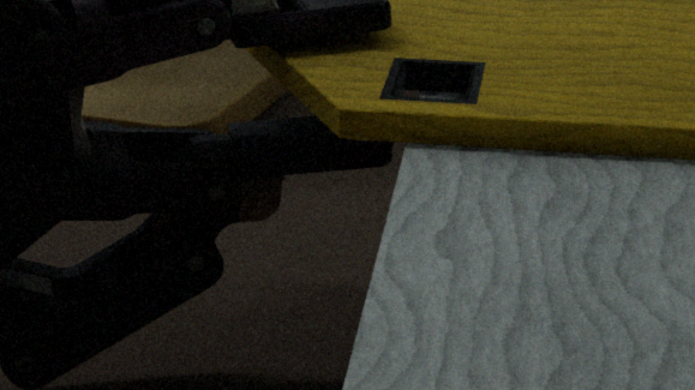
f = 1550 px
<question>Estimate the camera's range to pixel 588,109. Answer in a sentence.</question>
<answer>Pixel 588,109 lies at roughly 32.7 centimeters from the camera.</answer>
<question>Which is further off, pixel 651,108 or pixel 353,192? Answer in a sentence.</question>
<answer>Of pixel 651,108 and pixel 353,192, the camera is farther from pixel 353,192.</answer>
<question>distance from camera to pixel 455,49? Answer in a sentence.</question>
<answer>Judging by eye, pixel 455,49 is 36.1 centimeters from the camera.</answer>
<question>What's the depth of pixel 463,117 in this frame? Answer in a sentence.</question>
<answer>The camera is separated from pixel 463,117 by 32.4 centimeters.</answer>
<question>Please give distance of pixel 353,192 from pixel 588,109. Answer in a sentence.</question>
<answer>The direct distance between pixel 353,192 and pixel 588,109 works out to 18.8 centimeters.</answer>
